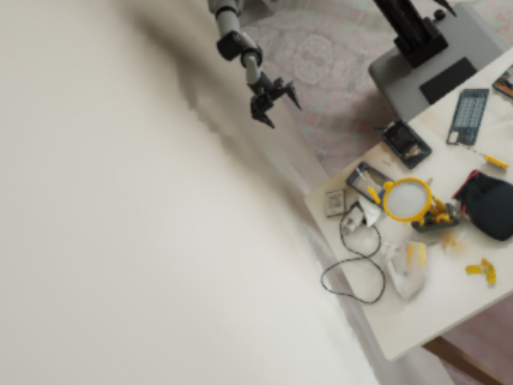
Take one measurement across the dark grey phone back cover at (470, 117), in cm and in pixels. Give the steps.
Actual span ~ 7.2 cm
Endpoints: (453, 113), (481, 121)
Span in the image = sqrt((481 - 453)**2 + (121 - 113)**2) = 29 px
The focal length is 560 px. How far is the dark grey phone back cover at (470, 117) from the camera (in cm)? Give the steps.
Distance = focal length * actual span / span in the image = 560 * 7.2 / 29 = 139.0 cm
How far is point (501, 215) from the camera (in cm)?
118.5
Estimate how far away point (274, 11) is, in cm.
330.3
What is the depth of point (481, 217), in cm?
120.8
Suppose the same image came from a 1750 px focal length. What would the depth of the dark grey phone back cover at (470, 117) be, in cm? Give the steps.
Distance = focal length * actual span / span in the image = 1750 * 7.2 / 29 = 434.5 cm
